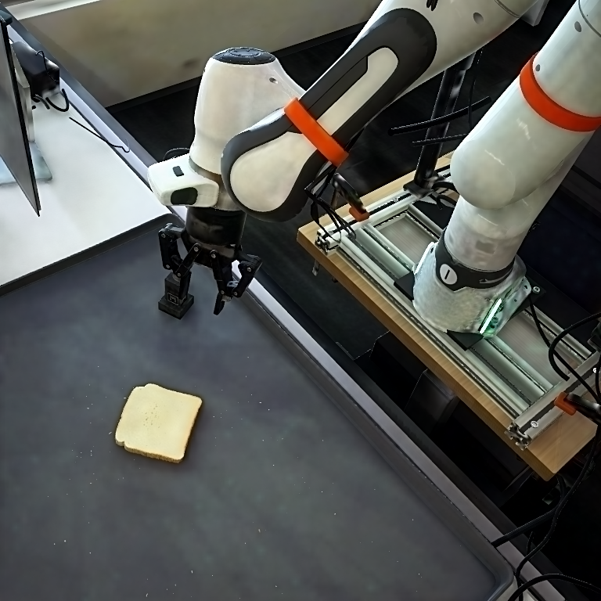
distance camera to the black cables at 518,592 (m):
0.866
Distance (the spot at pixel 319,404, the bread slice at 145,415) (m):
0.256
the spot at pixel 319,404 depth value (m):
1.020
true distance the spot at pixel 160,235 to the spot at pixel 3,282 (m):
0.358
range to the spot at pixel 3,282 (m):
1.089
